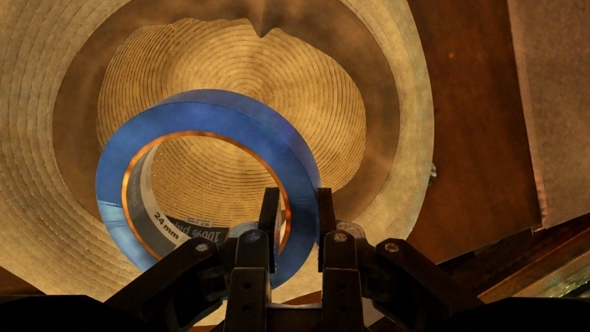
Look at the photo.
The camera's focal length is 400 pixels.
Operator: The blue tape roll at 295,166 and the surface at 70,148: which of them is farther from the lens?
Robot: surface at 70,148
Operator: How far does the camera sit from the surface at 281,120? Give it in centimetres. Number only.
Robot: 19.3
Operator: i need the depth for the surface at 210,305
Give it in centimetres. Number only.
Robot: 15.2
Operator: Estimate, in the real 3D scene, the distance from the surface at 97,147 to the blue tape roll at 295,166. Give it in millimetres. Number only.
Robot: 160
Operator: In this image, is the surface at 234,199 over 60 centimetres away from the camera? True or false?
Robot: false
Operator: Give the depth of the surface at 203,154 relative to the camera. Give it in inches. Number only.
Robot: 14.0
